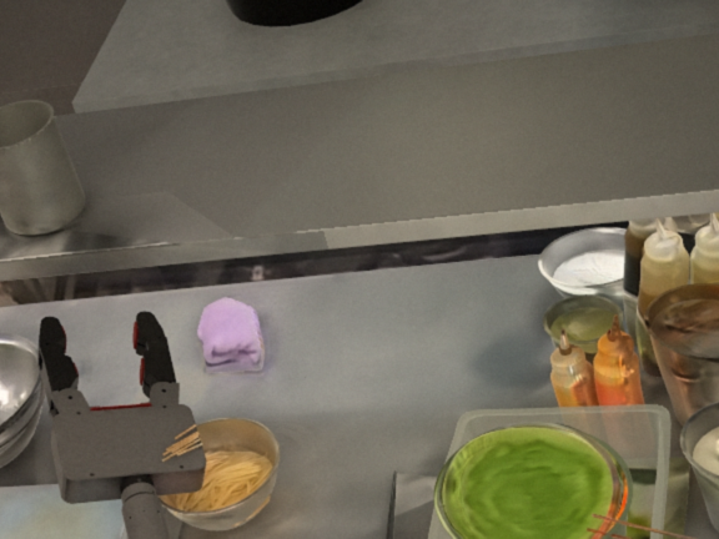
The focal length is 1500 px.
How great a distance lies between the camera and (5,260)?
5.410 ft

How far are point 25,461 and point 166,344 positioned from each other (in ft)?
0.97

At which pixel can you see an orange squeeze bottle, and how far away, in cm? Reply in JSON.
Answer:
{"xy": [609, 364], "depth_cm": 177.7}

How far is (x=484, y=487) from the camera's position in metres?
1.62

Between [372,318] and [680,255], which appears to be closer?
[680,255]

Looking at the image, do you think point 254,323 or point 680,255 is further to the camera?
point 254,323

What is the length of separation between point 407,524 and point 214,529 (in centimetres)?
24.6

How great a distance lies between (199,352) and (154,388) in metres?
0.30

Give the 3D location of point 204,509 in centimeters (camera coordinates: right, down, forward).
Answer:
(-19.6, 30.4, 189.8)

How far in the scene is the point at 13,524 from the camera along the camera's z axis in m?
1.96

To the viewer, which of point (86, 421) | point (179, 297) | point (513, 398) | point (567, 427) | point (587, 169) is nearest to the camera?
point (587, 169)

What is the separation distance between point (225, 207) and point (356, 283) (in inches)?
26.15

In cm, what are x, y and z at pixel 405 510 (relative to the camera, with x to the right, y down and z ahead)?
(5.7, 30.0, 187.1)

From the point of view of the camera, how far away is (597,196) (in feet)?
4.94

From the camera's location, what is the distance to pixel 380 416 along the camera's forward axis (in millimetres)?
2030

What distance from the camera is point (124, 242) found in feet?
5.33

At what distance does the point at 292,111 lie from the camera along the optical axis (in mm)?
1771

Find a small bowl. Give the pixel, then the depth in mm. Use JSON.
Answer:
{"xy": [222, 429], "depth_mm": 1979}

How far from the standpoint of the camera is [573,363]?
70.67 inches
